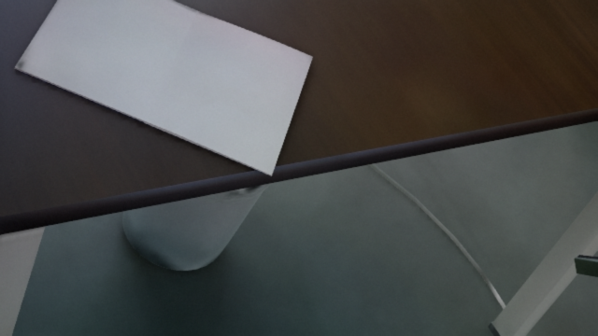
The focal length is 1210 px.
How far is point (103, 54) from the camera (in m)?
1.375
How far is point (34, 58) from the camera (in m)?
1.334
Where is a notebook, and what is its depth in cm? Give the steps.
Location: (215, 93)
Opposite edges: (48, 14), (292, 116)
Apparent size = sqrt((292 - 48)^2 + (116 - 14)^2) = 264 px
True size ≈ 30.3 cm
Depth = focal length * true size / apparent size = 1210 * 30.3 / 264 = 138.9 cm
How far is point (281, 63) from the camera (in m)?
1.466
